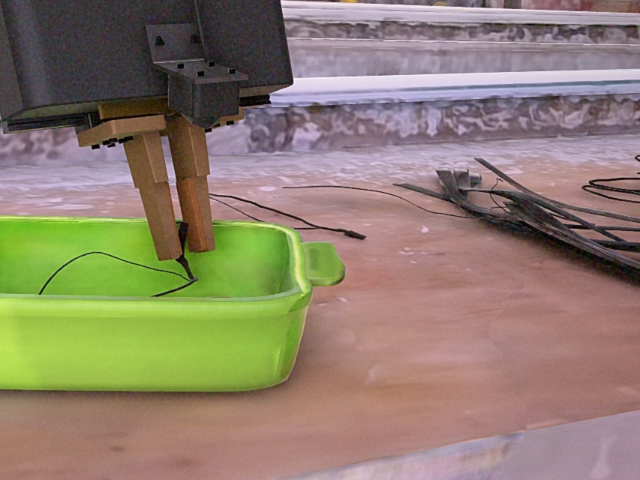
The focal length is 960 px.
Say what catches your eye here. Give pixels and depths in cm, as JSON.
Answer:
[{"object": "long white board", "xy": [387, 86], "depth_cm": 86.5}, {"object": "long dark strip", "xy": [482, 161], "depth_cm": 73.3}]

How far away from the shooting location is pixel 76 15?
40.8 centimetres

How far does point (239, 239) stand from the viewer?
0.485m

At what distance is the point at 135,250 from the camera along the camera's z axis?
1.590 feet

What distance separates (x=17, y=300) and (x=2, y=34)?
114 millimetres

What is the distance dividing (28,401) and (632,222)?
0.441 metres

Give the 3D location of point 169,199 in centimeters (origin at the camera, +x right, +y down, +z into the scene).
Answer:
(-7.0, -1.9, 44.7)

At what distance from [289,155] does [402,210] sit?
0.176 m

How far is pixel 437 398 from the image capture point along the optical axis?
40.5 cm

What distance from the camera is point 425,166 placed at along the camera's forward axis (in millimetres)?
802

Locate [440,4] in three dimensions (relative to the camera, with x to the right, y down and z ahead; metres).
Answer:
(0.292, -0.572, 2.337)

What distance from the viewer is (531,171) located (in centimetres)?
79.8

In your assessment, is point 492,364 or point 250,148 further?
point 250,148

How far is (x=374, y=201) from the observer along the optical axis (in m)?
0.693

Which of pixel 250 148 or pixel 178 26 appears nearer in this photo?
pixel 178 26

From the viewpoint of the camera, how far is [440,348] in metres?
0.454

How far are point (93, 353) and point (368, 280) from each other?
192 millimetres
